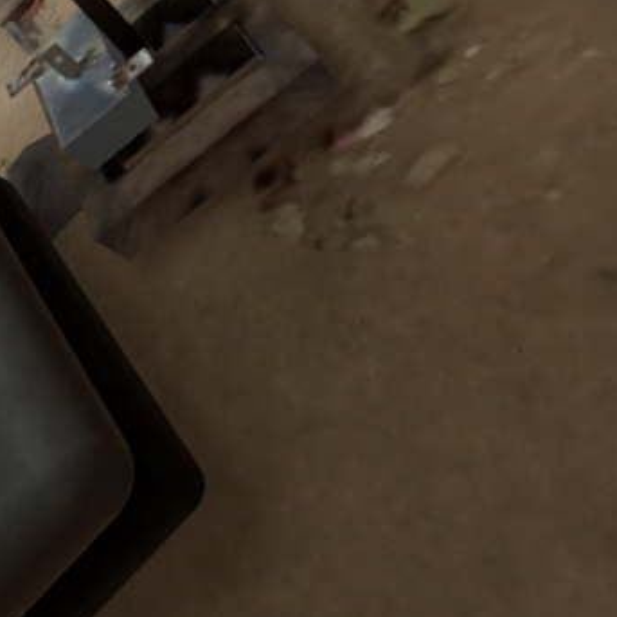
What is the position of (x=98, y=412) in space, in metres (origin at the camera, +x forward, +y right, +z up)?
(0.468, -0.158, -0.076)

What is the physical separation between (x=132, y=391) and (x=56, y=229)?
1.069 ft

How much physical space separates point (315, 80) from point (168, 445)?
0.379 m

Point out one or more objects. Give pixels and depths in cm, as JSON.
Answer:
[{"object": "blue-grey box", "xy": [90, 81], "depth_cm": 65.5}]

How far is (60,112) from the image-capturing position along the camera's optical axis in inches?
25.95

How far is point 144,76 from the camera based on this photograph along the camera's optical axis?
27.31 inches

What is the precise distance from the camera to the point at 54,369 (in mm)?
472

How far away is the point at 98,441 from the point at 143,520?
0.266 feet

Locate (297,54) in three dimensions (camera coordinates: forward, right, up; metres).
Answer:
(0.617, -0.013, 0.260)

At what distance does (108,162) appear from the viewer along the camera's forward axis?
27.72 inches

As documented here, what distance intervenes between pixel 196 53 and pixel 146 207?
0.193 metres

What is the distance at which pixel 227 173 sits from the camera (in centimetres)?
66.9

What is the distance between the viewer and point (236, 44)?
696 millimetres

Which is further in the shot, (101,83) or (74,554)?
(101,83)

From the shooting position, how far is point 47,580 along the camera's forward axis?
0.451 meters

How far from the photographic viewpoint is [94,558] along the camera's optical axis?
485 millimetres
